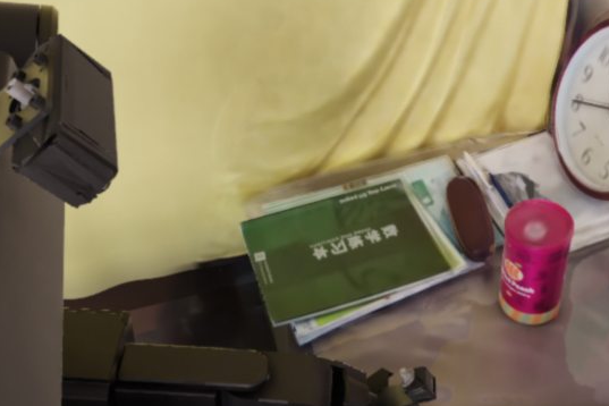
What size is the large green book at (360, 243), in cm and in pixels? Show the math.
Real size ≈ 25.7 cm
Edges: (255, 275), (427, 224)
Apparent size = √((427 − 255)² + (275 − 224)²) = 179 px
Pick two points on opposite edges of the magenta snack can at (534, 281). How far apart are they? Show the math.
Real size ≈ 7.7 cm
Edges: (501, 276), (563, 286)
Apparent size = √((563 − 501)² + (286 − 276)²) = 63 px
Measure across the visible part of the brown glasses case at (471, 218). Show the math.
Real size ≈ 5.8 cm
Edges: (451, 224), (489, 213)
Apparent size = √((489 − 451)² + (224 − 213)²) = 40 px
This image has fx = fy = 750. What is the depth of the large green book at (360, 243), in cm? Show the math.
Distance = focal length × real size ÷ apparent size = 750 × 25.7 ÷ 179 = 107.7 cm
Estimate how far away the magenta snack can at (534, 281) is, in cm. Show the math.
Distance = focal length × real size ÷ apparent size = 750 × 7.7 ÷ 63 = 91.7 cm
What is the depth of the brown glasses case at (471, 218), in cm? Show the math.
Distance = focal length × real size ÷ apparent size = 750 × 5.8 ÷ 40 = 108.8 cm
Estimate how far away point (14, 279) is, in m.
0.376
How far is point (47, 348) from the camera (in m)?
0.402
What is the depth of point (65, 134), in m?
0.323
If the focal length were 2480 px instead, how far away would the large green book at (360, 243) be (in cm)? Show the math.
Distance = focal length × real size ÷ apparent size = 2480 × 25.7 ÷ 179 = 356.1 cm
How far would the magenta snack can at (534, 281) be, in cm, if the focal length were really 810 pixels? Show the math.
Distance = focal length × real size ÷ apparent size = 810 × 7.7 ÷ 63 = 99.0 cm
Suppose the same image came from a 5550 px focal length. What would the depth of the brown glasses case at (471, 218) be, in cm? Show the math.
Distance = focal length × real size ÷ apparent size = 5550 × 5.8 ÷ 40 = 804.8 cm
